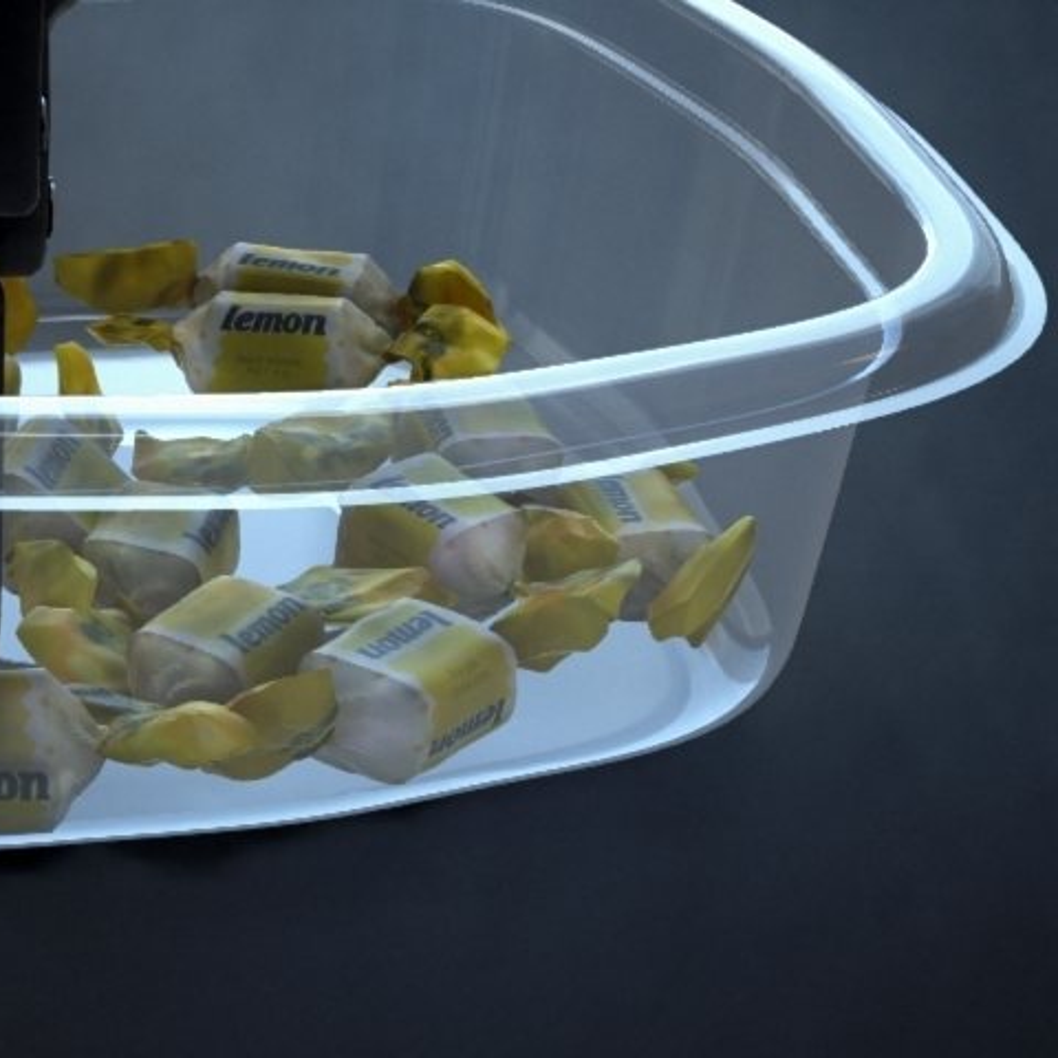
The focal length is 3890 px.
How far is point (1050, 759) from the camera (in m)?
0.42
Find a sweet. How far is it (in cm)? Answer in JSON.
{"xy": [230, 336], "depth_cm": 47.0}
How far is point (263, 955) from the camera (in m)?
0.37
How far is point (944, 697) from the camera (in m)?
0.43
